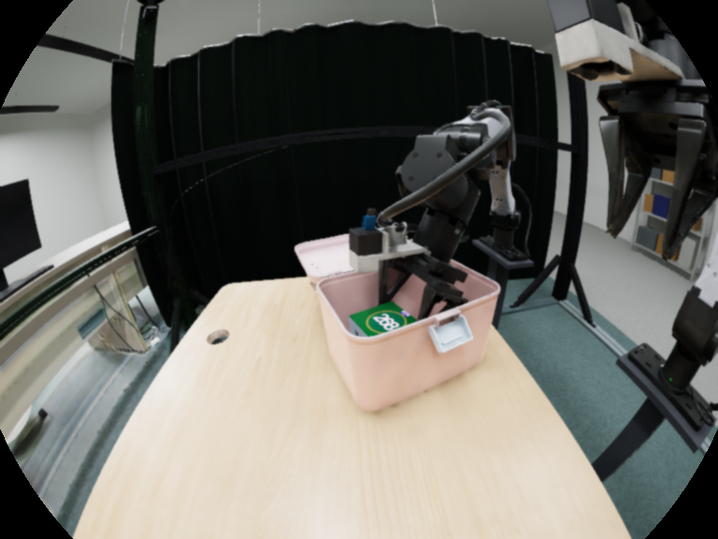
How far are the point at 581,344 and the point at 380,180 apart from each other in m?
1.509

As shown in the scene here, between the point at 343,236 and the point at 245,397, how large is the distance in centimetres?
35.6

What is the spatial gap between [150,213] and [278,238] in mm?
747

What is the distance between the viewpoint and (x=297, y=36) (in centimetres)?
111.2

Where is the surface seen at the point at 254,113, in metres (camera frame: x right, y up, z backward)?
(-0.572, 0.854, -1.240)

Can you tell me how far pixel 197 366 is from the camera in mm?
385

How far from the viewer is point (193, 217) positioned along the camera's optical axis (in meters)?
1.453

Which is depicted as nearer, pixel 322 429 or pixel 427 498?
pixel 427 498

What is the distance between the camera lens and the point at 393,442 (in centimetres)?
26.2

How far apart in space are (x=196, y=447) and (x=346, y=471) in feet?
0.619

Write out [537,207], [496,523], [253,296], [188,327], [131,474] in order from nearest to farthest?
[496,523] < [131,474] < [253,296] < [188,327] < [537,207]

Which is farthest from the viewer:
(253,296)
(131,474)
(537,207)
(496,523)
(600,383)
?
(537,207)

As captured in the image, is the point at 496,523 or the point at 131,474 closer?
the point at 496,523

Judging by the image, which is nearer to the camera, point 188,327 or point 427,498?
point 427,498

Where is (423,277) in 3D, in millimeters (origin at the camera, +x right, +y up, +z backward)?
(73, -9, -300)

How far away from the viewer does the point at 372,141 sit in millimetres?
1418

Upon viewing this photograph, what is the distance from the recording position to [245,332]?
18.80 inches

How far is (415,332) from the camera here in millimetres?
273

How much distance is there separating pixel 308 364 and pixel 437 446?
0.227 metres

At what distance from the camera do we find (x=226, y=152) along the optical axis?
1.039 m

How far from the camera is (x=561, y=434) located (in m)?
0.218

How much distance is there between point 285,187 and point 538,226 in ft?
5.748

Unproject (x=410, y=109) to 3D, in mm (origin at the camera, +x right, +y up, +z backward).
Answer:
(293, 905, -1325)
